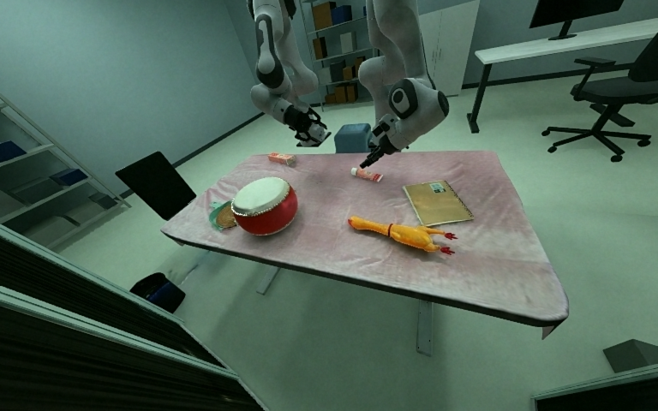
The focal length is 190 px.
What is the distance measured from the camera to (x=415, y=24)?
0.544m

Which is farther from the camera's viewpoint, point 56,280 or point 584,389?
point 56,280

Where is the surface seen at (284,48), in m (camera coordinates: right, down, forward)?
(-0.224, -0.782, 0.955)

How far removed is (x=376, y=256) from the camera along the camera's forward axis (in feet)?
1.820

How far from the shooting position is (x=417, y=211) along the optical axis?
640 millimetres

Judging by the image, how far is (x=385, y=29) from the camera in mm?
555

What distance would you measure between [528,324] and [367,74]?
0.983m

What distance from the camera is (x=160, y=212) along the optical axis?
142.2cm

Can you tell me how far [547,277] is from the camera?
1.405ft

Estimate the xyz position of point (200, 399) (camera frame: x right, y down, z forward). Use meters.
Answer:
(-0.383, 0.577, 0.571)

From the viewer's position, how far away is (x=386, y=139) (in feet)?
2.191

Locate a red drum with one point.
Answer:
[273,196]

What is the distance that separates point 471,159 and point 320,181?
2.133 feet

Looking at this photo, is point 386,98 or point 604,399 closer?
point 604,399

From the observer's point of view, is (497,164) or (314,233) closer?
(314,233)

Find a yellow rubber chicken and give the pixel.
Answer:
[414,234]

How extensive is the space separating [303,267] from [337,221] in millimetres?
202

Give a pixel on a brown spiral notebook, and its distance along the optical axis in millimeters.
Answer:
[424,203], 662 millimeters

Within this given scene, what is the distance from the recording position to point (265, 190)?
694 mm

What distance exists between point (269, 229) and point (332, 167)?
1.596 feet
